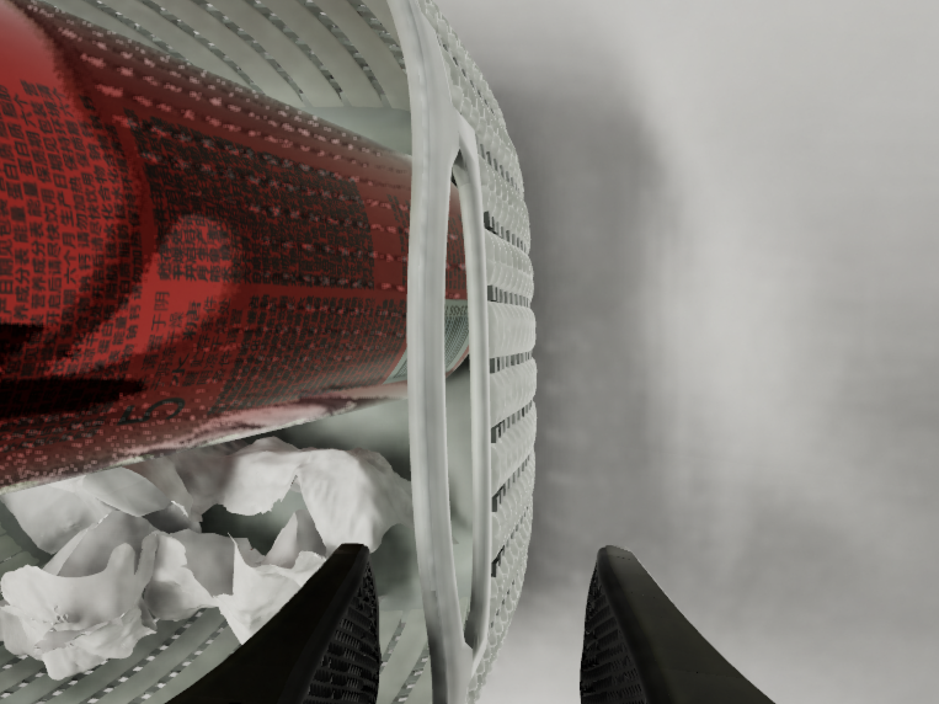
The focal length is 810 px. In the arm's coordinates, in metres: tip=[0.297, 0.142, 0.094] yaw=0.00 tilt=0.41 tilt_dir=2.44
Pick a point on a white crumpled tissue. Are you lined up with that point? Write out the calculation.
White crumpled tissue: pixel (97, 602)
Spot straight below the gripper: (595, 487)
Gap right in the image ≈ -0.106 m
Gap up in the image ≈ -0.025 m
Image right, in the arm's axes = (cos(yaw), sin(yaw)) = (cos(0.00), sin(0.00)) = (1.000, 0.000)
Image up, in the arm's axes = (-sin(yaw), cos(yaw)) = (0.000, 1.000)
Move = gap right · image right + gap up · image up = -0.106 · (1.000, 0.000) + (-0.025) · (0.000, 1.000) = (-0.106, -0.025) m
New position = tip + move = (0.297, 0.142) + (-0.106, -0.025) = (0.191, 0.117) m
Distance to move = √((-0.106)² + (-0.025)²) = 0.109 m
Lined up (within 0.02 m)? 0.109 ≥ 0.02, so no
